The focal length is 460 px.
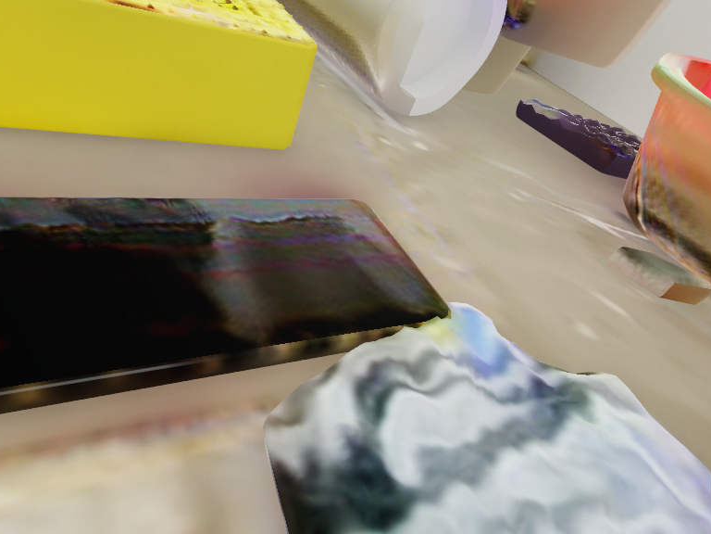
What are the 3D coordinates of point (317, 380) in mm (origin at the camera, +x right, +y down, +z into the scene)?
(-11, 31, 124)

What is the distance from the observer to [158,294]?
0.408 ft

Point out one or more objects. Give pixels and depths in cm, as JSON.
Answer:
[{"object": "black phone", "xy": [165, 263], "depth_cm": 13.4}]

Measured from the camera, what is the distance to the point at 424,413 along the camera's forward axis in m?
0.125

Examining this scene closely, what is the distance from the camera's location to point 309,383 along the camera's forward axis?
12.2 centimetres

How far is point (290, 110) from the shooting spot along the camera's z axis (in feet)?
0.717

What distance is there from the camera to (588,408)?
0.152 m

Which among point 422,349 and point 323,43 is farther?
point 323,43

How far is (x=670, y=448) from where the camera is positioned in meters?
0.154

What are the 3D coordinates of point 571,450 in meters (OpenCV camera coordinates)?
(0.061, 0.052, 0.137)

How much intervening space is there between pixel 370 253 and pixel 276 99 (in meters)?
0.093

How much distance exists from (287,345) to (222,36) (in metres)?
0.133

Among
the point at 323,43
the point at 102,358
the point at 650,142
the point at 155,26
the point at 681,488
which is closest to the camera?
the point at 102,358

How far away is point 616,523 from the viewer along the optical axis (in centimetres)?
12.3

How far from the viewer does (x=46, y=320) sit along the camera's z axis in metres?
0.106

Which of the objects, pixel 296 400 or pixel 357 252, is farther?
pixel 357 252

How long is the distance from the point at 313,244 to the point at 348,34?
20.7 centimetres
